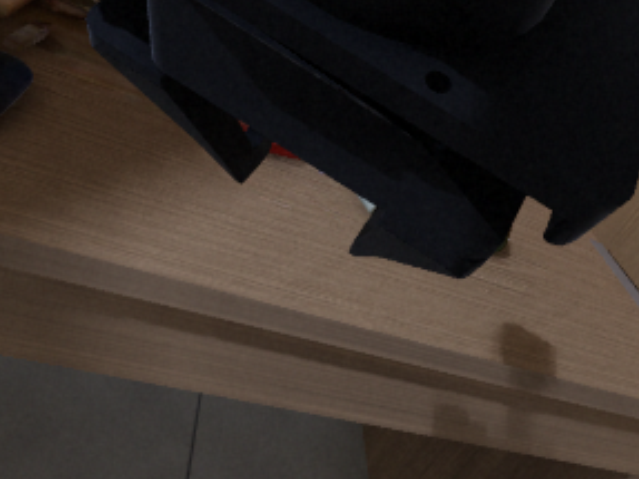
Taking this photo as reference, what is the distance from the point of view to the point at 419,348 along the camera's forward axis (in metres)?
0.455

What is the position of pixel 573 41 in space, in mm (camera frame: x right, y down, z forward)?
(42, -33, 82)

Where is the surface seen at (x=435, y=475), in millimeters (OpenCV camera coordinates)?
(224, 409, 1049)

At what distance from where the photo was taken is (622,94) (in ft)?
0.259

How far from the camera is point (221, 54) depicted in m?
0.088

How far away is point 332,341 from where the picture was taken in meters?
0.443

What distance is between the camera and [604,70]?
0.081 metres

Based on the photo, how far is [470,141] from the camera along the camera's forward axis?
73 mm

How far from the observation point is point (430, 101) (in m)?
0.071

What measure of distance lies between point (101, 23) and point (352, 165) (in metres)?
0.054

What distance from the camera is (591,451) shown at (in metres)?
0.606

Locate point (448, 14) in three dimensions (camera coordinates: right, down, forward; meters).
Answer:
(0.018, -0.031, 0.070)

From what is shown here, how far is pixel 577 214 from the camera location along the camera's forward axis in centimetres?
7.3
